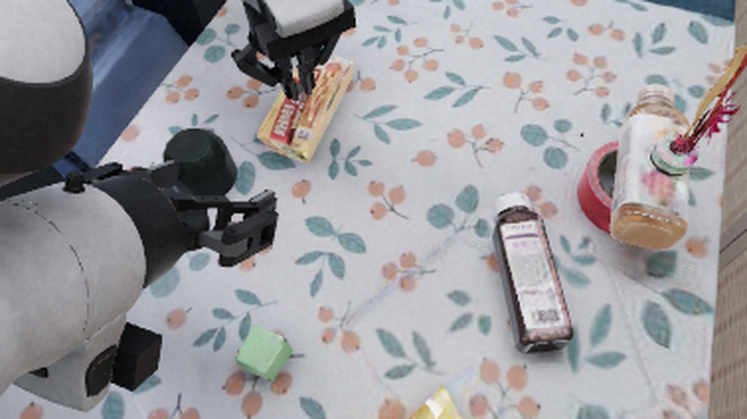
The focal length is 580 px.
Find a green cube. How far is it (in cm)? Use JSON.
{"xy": [267, 352], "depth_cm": 55.2}
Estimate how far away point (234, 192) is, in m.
0.694
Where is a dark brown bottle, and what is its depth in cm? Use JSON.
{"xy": [522, 281], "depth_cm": 57.4}
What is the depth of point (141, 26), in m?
0.924
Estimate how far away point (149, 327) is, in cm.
60.6
